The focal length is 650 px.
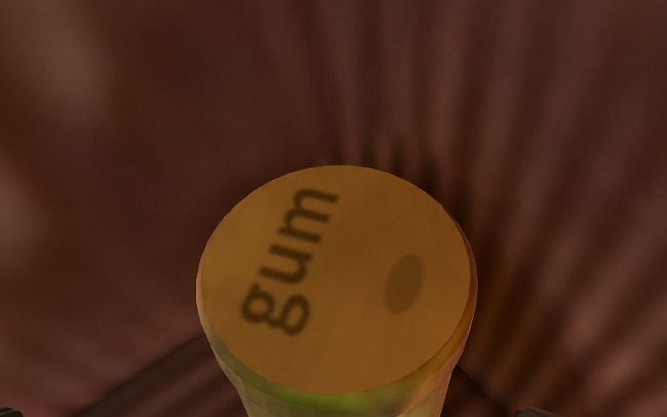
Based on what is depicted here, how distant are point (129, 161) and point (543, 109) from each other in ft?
0.300

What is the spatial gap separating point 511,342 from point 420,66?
0.279 ft

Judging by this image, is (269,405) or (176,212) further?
(176,212)

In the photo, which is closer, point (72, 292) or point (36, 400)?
point (72, 292)

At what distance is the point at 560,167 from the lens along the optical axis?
13.4 centimetres

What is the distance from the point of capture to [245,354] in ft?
0.456

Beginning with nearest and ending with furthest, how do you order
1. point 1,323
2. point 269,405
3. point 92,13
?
point 92,13 → point 269,405 → point 1,323

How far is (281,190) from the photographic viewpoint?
6.54 inches

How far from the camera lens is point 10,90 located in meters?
0.118

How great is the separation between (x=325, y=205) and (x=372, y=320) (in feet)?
0.110

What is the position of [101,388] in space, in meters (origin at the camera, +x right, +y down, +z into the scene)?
(-0.078, 0.061, 0.218)

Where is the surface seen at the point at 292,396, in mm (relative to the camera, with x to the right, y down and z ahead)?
(-8, 39, 135)

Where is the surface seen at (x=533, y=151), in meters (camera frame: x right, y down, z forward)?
(0.042, -0.012, 0.138)

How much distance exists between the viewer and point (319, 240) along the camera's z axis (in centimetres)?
15.6

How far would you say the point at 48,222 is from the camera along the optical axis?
0.148 metres

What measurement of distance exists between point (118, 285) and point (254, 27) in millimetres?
84

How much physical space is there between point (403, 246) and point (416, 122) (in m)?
0.034

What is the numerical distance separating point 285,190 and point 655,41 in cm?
9.2

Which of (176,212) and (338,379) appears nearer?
(338,379)

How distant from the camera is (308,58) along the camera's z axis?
0.162m

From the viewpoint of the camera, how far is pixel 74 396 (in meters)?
0.210

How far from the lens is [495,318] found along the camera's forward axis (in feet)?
0.616

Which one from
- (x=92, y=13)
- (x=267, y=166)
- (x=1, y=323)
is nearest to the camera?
(x=92, y=13)
